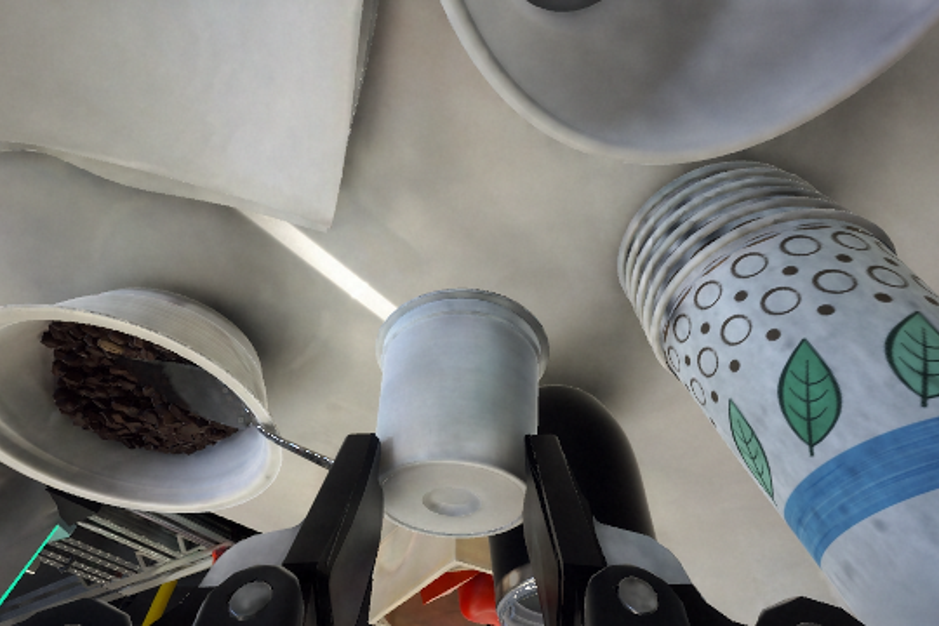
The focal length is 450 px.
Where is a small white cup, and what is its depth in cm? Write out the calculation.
Pixel: (492, 366)
Opposite edges: (462, 289), (462, 537)
Apparent size = 537 - 289 = 248 px
Physical size: about 6.2 cm
Distance from the camera = focal length * physical size / apparent size = 450 * 6.2 / 248 = 11.2 cm
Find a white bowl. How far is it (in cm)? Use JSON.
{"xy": [9, 362], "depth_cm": 22.4}
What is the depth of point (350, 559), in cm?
7.4
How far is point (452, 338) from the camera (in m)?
0.11
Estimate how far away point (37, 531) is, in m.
0.43
